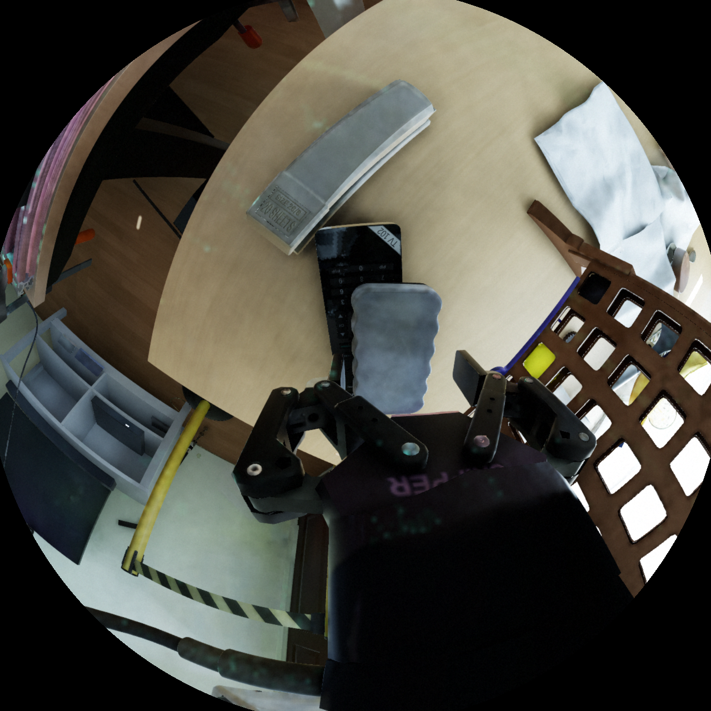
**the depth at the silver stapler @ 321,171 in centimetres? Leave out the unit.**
10.2

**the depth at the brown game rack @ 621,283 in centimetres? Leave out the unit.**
9.4

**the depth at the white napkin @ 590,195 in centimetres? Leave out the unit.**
12.4

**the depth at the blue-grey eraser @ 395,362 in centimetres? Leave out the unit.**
17.5

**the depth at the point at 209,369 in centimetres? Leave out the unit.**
23.4

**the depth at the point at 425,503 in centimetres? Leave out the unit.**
4.3

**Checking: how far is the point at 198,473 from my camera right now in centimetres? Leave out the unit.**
139.9

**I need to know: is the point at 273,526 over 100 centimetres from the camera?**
Yep.

